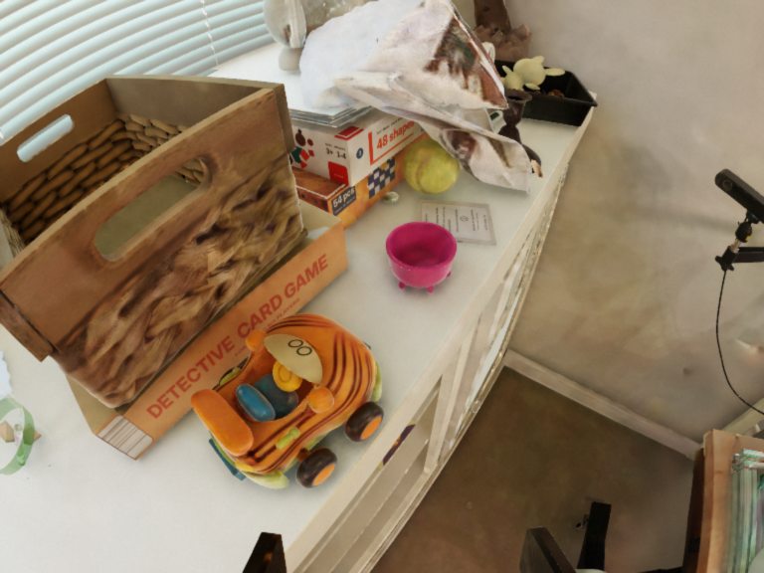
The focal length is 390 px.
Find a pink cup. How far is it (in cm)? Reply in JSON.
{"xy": [434, 252], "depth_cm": 34.8}
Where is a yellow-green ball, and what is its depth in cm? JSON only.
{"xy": [421, 163], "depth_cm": 37.7}
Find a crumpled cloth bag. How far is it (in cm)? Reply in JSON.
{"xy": [418, 51], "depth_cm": 28.0}
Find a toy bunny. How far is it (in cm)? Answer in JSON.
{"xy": [532, 72], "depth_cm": 57.6}
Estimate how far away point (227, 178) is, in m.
0.198
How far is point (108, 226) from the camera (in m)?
0.311
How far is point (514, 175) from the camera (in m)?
0.383
